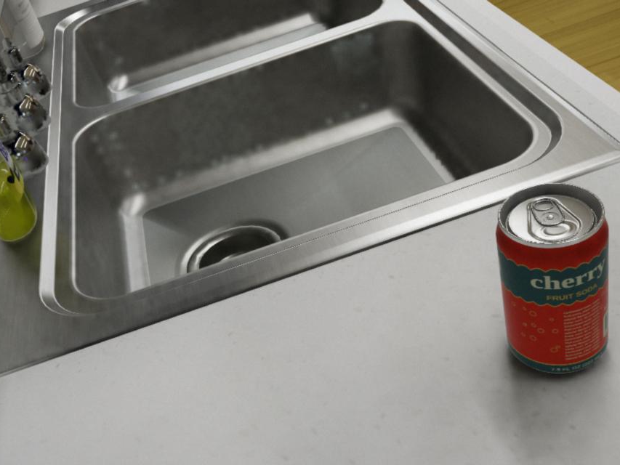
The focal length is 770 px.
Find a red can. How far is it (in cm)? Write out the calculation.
Location: (570, 327)
Edge pixels: (552, 183), (552, 372)
Apparent span = 372 - 183 = 189 px
Real span: about 10.9 cm
Distance from the camera = focal length * real span / apparent span = 770 * 10.9 / 189 = 44.4 cm
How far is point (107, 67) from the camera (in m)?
1.247
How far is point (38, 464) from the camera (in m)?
0.498
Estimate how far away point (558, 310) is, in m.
0.413
